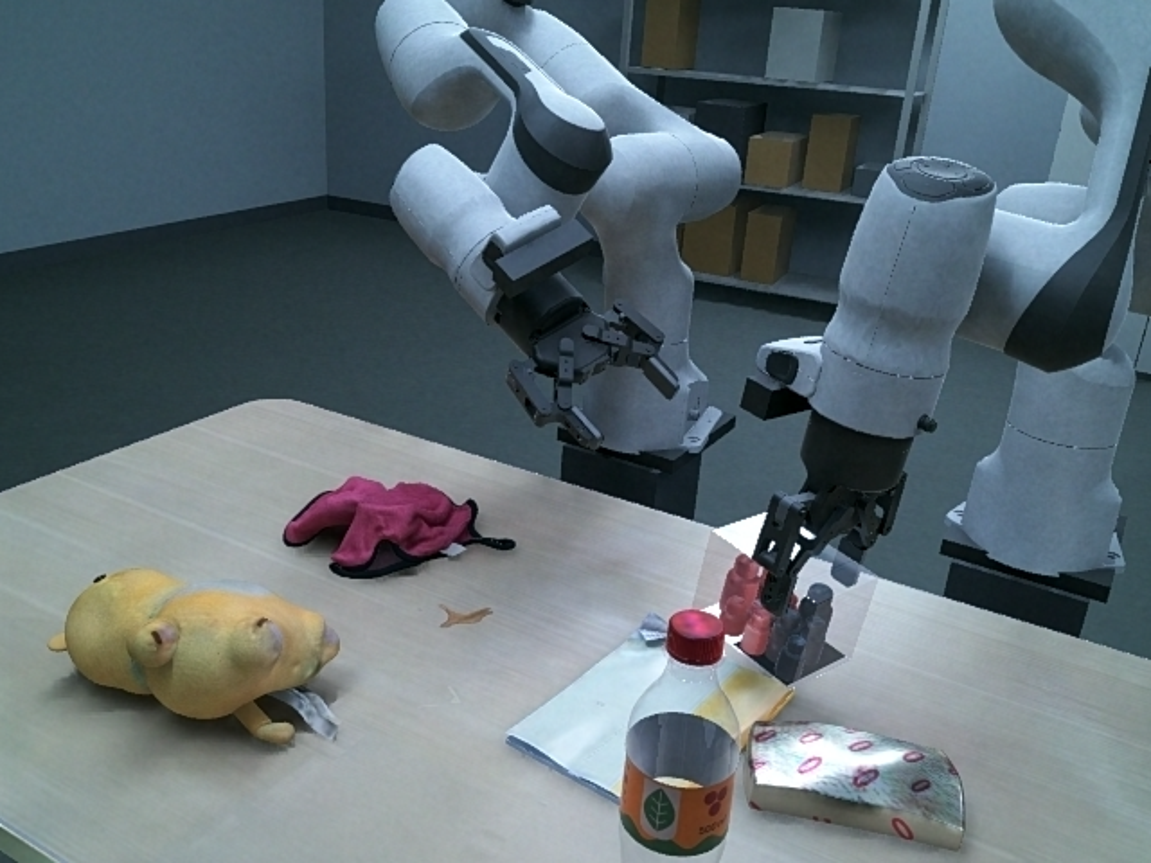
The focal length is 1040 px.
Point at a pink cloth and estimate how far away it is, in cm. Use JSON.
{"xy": [387, 540], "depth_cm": 101.1}
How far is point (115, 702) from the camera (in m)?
0.813
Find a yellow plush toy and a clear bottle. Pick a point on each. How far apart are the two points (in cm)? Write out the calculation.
Yellow plush toy: at (142, 617), depth ≈ 78.5 cm
Clear bottle: at (662, 730), depth ≈ 53.3 cm
Gap across the image ≈ 37.3 cm
Depth gap = 78.5 - 53.3 = 25.2 cm
Distance = sqrt(gap across the image^2 + depth gap^2) = sqrt(37.3^2 + 25.2^2) = 45.0 cm
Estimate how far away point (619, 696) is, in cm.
85.2
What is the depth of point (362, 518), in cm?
100.8
